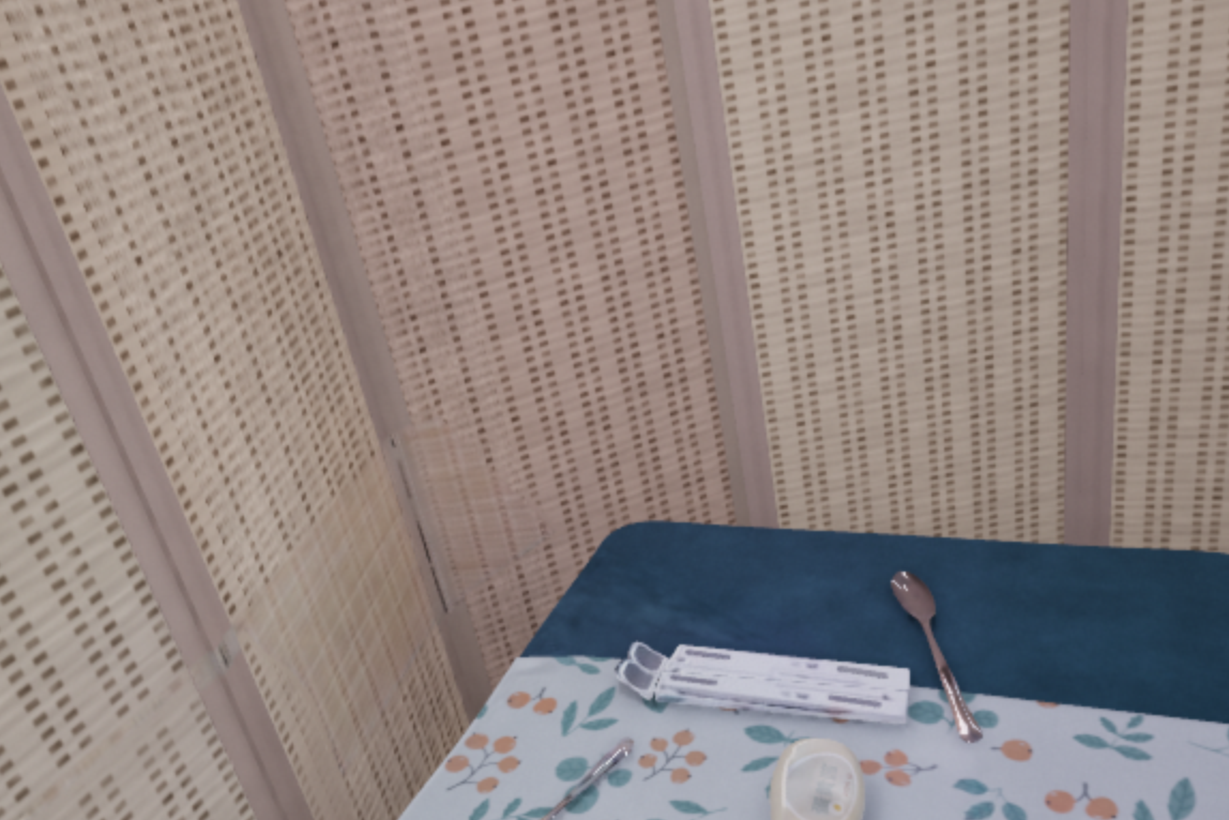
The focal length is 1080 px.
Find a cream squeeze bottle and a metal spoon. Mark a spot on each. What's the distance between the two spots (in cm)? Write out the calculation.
Cream squeeze bottle: at (812, 801), depth ≈ 82.1 cm
Metal spoon: at (915, 598), depth ≈ 107.6 cm
Offset in the image plane ≈ 21.3 cm
Depth offset = 107.6 − 82.1 = 25.5 cm
Total distance = √(offset in the image plane² + depth offset²) = √(21.3² + 25.5²) = 33.2 cm
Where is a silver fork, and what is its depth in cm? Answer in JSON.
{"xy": [621, 748], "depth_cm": 97.5}
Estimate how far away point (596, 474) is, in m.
1.418
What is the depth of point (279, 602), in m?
1.037
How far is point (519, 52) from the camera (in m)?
1.180
